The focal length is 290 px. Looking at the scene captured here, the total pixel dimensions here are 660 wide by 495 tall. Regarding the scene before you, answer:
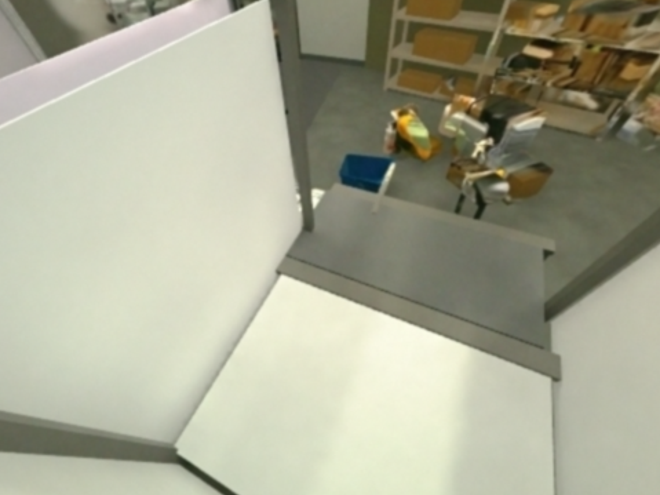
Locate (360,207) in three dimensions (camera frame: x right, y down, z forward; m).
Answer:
(0.167, -0.217, 1.555)

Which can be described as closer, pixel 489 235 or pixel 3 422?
pixel 3 422

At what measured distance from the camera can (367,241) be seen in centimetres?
141.2

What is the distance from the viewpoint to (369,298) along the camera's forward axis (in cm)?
123.0

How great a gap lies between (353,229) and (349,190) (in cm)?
29.0

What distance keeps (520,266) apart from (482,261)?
0.501 feet

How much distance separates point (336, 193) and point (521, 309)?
1006 millimetres

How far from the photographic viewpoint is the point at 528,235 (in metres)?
1.419

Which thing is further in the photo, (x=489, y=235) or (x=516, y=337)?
(x=489, y=235)

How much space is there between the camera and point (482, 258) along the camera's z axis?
4.399ft

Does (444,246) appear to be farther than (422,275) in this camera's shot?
Yes

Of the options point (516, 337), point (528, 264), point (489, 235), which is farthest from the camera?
point (489, 235)

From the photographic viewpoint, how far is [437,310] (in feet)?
3.912

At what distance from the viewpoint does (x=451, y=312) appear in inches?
46.72

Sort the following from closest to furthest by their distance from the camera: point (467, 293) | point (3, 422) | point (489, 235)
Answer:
1. point (3, 422)
2. point (467, 293)
3. point (489, 235)

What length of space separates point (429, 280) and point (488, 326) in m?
0.272

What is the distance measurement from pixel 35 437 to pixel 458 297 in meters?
1.274

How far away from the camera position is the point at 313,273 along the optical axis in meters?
1.310

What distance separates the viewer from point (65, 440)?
53.9 cm

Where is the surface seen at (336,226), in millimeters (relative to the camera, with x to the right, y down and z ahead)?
(39, -108, 1475)

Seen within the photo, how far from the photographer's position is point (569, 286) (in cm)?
108.4

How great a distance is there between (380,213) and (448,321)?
628 millimetres

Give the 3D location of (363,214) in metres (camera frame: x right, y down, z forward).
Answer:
(0.178, -0.176, 1.524)
